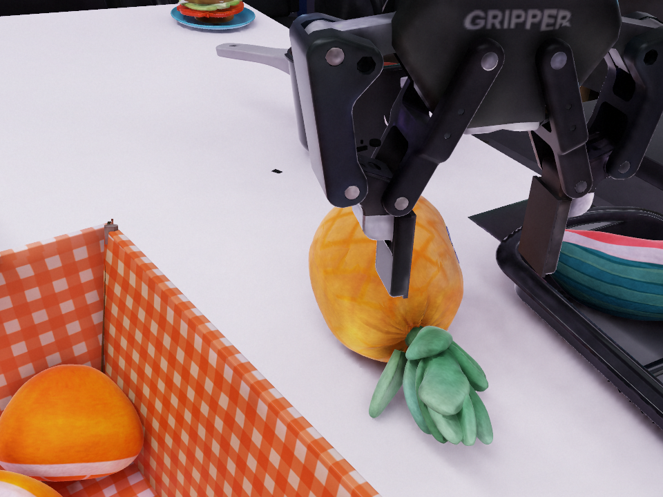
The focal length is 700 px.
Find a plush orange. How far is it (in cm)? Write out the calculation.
Position in the image: (47, 423)
Edges: (63, 364), (69, 481)
Apparent size = sqrt((69 - 63)^2 + (481 - 364)^2) = 117 px
Real size ≈ 4.5 cm
Distance from the camera = focal length * real size / apparent size = 700 * 4.5 / 117 = 26.9 cm
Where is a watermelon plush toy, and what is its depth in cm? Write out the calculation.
Position in the image: (622, 269)
Edges: (645, 320), (653, 240)
Apparent size = sqrt((653 - 645)^2 + (320 - 240)^2) = 80 px
Real size ≈ 5.1 cm
Distance from the camera = focal length * real size / apparent size = 700 * 5.1 / 80 = 44.6 cm
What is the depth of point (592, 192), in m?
0.28
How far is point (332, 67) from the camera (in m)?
0.21
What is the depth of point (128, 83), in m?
0.68
